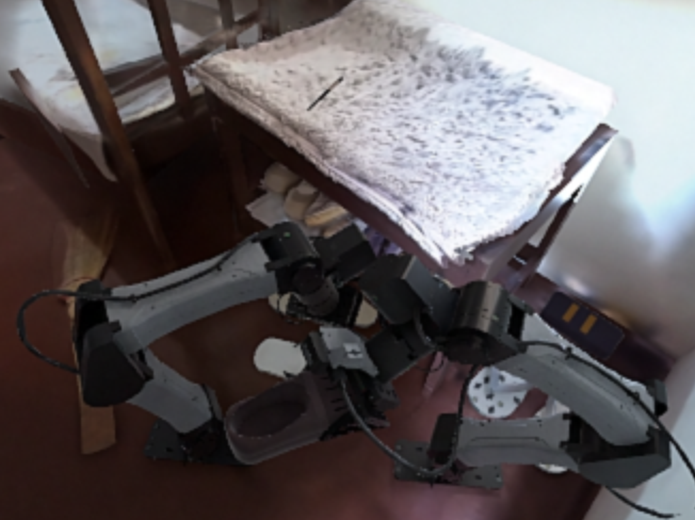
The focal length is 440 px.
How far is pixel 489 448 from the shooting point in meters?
0.64

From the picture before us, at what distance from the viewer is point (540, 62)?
0.82 metres

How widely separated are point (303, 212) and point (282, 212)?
0.293 feet

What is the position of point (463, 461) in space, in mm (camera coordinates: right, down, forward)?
(183, 318, 690)

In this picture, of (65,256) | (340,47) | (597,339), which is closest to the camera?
(340,47)

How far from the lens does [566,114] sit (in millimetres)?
737

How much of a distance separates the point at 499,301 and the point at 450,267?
0.545 ft

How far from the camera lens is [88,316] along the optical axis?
1.715 ft

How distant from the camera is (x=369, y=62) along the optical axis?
0.85 metres

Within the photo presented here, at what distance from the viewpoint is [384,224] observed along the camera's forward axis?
2.224ft

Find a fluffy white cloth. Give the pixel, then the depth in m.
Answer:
[442,86], 0.806 m

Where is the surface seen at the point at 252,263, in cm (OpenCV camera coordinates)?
(-11.2, 0.4, 52.3)

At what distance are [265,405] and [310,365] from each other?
0.12 m

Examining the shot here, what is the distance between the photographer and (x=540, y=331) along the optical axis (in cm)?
46.2

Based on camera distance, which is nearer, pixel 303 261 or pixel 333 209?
pixel 303 261

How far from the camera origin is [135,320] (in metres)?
0.47

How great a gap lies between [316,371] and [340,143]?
0.36 metres
